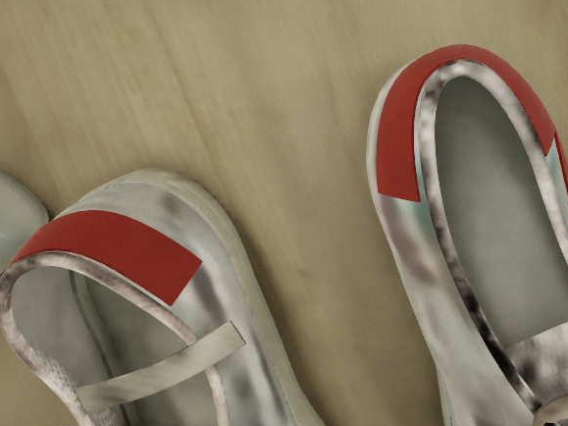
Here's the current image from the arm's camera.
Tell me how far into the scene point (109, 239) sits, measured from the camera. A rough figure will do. 5 inches.
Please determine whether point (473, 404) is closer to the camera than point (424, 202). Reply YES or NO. NO.
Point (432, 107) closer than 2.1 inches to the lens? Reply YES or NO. NO.
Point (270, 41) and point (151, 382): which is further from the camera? Point (270, 41).
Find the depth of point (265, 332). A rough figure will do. 7 inches.
